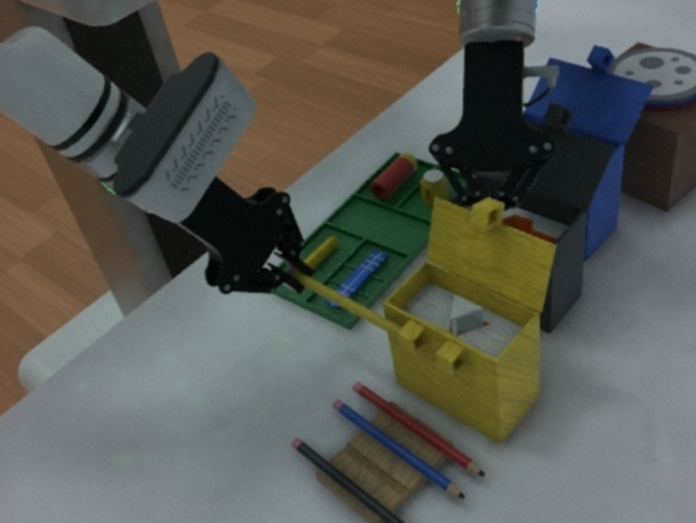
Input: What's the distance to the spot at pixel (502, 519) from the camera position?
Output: That's 575 mm.
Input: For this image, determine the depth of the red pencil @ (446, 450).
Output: Its depth is about 603 mm.
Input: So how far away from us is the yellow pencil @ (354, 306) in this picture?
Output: The depth is 618 mm.
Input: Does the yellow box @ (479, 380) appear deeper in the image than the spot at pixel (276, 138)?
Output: nope
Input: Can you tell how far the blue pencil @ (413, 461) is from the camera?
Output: The depth is 601 mm.
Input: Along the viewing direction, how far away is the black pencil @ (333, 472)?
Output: The depth is 603 mm.
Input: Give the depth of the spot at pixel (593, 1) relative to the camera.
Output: Roughly 1085 mm from the viewpoint.
